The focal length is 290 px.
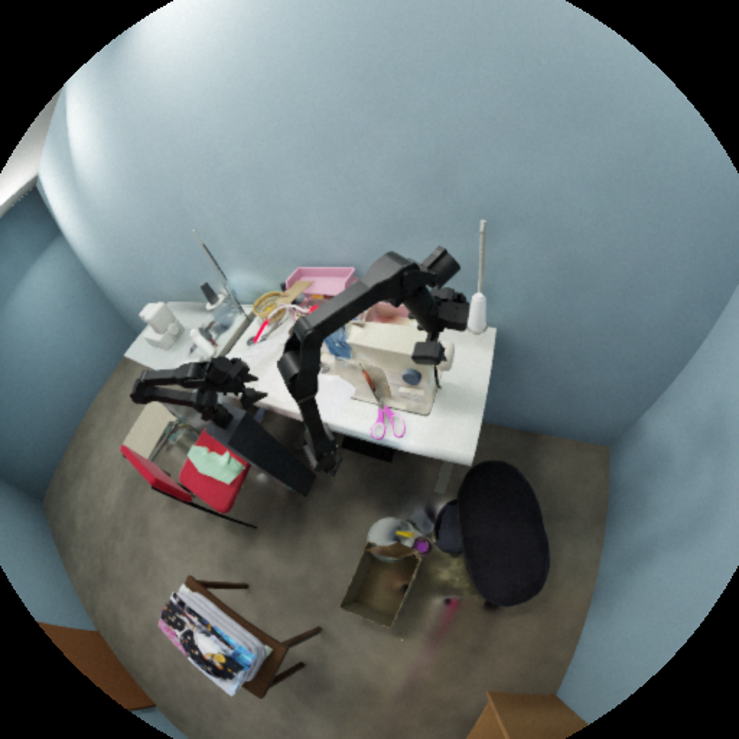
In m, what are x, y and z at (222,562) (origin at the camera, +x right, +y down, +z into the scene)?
(-0.857, 1.128, 1.269)

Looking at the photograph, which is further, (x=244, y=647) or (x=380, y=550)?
(x=380, y=550)

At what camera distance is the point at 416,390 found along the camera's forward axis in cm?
79.1

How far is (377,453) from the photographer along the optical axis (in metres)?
1.48

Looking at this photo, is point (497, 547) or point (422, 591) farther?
point (422, 591)

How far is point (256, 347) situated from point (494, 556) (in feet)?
4.16

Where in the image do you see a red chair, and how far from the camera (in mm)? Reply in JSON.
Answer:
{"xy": [197, 481], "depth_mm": 1215}

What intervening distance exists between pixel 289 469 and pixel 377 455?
0.47 meters

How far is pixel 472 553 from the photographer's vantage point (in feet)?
3.06

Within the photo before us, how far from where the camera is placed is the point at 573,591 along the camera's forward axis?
0.84 m

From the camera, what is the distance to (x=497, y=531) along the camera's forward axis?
36.28 inches

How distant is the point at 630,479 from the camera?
2.994 feet

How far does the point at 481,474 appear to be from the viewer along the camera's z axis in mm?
1120

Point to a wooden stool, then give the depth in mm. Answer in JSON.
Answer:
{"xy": [270, 666], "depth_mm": 596}

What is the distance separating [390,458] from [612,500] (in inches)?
49.66

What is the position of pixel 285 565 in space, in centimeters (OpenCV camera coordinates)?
(-44.7, 103.6, 123.7)

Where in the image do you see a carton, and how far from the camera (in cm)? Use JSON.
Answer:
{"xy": [381, 585], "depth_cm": 110.0}

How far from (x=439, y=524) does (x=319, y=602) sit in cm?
72.7

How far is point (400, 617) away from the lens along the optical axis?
99.1 cm

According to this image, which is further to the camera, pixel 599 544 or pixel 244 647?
pixel 599 544
